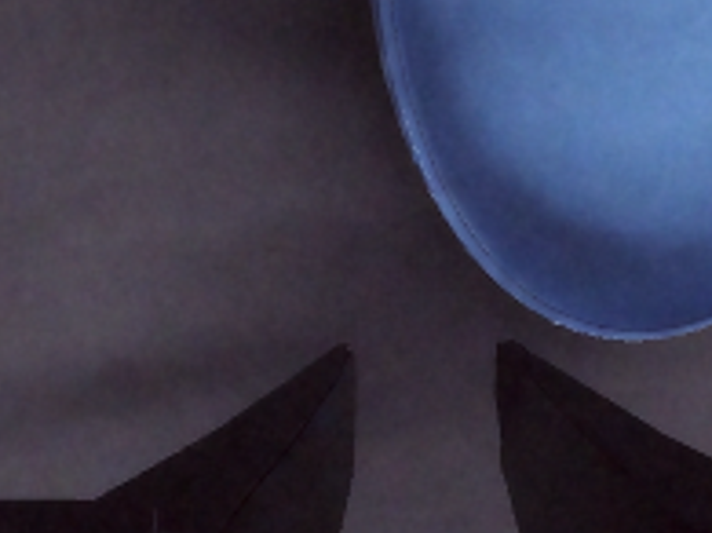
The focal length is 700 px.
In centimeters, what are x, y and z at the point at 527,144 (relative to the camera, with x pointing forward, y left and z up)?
(17.3, -4.4, 3.1)

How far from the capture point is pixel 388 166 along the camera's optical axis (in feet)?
0.540

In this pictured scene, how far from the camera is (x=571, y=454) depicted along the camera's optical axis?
7.6 cm

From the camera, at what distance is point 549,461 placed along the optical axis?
83 mm

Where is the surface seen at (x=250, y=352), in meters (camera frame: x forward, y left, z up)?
(0.165, 0.024, -0.020)

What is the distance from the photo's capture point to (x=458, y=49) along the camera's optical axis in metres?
0.157

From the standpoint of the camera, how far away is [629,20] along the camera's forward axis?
174 mm

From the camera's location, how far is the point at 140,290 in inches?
5.88

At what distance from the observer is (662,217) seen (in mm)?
203

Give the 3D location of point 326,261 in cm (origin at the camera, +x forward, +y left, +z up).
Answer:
(16.6, 0.6, 0.1)

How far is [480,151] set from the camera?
6.58 inches

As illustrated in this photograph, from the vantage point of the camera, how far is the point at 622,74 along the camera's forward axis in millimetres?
179
